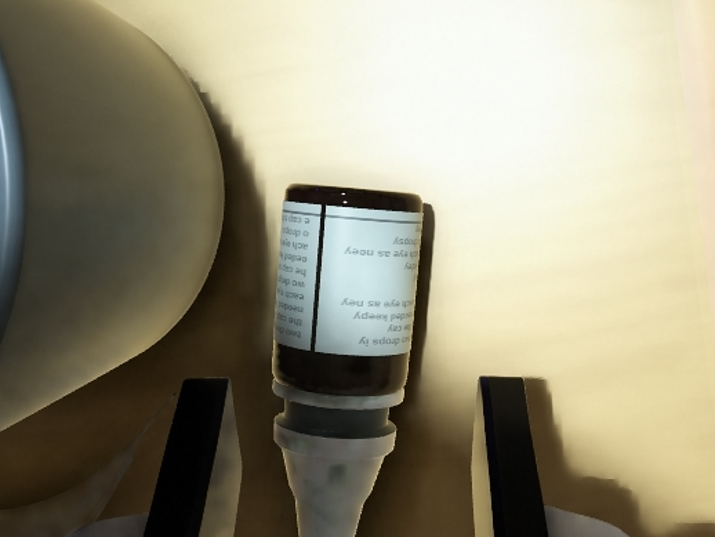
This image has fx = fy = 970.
Q1. Straight-line distance, gripper fingertips to the spot at pixel x=652, y=463?
1) 4.8 inches
2) 2.7 inches
A1. 2)

